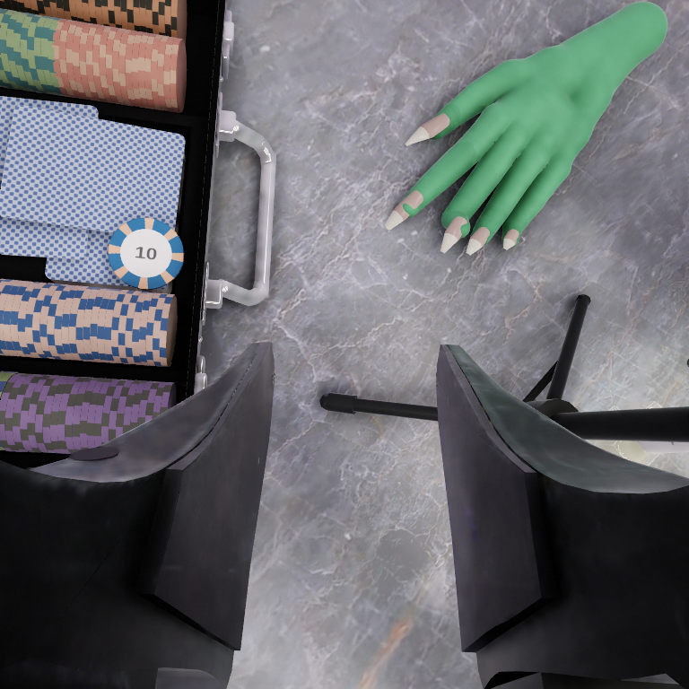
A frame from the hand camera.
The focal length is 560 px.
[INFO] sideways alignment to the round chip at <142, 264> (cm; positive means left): 11.4
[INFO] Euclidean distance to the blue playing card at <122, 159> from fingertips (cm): 23.0
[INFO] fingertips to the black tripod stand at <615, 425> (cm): 14.5
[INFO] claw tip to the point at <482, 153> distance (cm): 25.8
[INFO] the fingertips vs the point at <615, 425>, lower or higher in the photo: higher
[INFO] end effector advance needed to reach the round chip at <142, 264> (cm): 12.0
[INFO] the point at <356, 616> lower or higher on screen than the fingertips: lower
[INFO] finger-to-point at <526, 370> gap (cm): 24.8
